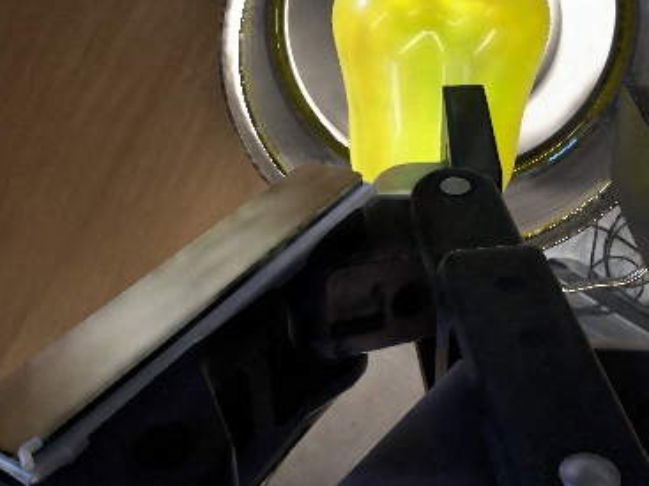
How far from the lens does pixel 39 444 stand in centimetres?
8.0

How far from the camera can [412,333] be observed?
127 mm

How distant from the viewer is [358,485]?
0.275 feet

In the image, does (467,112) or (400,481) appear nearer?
(400,481)

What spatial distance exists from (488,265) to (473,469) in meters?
0.024

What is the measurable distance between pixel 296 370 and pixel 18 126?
0.475 feet

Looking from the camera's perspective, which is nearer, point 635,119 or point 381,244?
point 381,244

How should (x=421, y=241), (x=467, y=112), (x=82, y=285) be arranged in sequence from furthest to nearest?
(x=82, y=285) > (x=467, y=112) > (x=421, y=241)

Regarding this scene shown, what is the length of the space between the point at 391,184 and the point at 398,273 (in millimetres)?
19

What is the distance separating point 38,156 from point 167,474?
180 mm

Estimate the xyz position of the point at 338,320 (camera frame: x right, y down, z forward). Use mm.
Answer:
(2, 10, 122)

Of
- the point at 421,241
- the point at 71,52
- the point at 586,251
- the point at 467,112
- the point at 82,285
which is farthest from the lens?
the point at 586,251

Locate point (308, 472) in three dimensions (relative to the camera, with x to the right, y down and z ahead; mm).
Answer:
(-20, 312, 1260)

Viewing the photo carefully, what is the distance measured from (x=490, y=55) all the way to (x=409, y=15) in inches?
0.68

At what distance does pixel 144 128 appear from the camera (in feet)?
0.777

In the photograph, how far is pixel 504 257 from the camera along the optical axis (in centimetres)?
10.0

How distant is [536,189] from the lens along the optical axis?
22.1 cm

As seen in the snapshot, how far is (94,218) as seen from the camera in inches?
9.96

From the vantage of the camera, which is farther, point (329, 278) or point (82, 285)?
point (82, 285)

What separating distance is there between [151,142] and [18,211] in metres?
0.045

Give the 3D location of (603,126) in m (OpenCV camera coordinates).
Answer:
(0.068, -0.028, 0.214)

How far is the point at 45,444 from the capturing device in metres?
0.082

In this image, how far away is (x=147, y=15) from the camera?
8.68 inches
